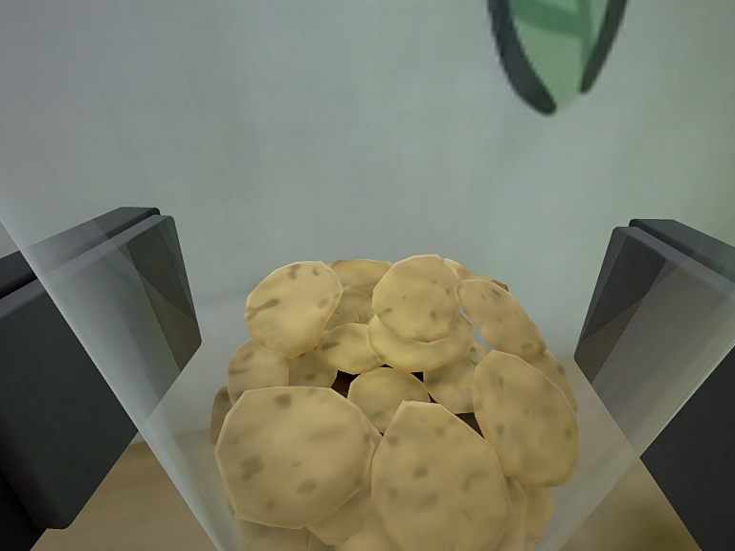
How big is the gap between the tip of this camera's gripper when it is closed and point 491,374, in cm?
2.5

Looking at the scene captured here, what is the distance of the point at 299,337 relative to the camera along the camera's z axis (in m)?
0.079

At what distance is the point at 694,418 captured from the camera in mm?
44

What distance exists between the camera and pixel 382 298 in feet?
0.274

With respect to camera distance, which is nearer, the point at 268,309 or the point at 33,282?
the point at 33,282

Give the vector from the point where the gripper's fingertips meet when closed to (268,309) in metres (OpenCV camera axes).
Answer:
(-0.024, 0.005, 0.013)

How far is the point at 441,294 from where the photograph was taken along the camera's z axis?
3.28 inches

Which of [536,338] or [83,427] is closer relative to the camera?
[83,427]

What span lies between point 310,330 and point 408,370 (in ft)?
0.071

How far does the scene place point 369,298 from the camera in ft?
0.327

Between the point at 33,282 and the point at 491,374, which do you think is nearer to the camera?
the point at 33,282

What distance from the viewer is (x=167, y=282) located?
6.3 centimetres

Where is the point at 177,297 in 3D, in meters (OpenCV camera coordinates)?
(-0.033, 0.004, 0.066)

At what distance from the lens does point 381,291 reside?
85mm

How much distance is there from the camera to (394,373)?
0.079m

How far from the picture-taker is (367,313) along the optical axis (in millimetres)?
98

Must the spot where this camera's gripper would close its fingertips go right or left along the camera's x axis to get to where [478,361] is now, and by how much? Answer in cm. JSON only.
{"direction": "right", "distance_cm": 2.1}

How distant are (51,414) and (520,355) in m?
0.073

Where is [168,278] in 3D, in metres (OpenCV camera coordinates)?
(-0.033, 0.001, 0.063)

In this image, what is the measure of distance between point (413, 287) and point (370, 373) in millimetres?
21

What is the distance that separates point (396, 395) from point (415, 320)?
1.5cm

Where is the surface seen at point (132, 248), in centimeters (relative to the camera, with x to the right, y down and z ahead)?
(-3.3, -0.4, 5.4)

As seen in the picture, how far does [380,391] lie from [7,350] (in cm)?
5.7
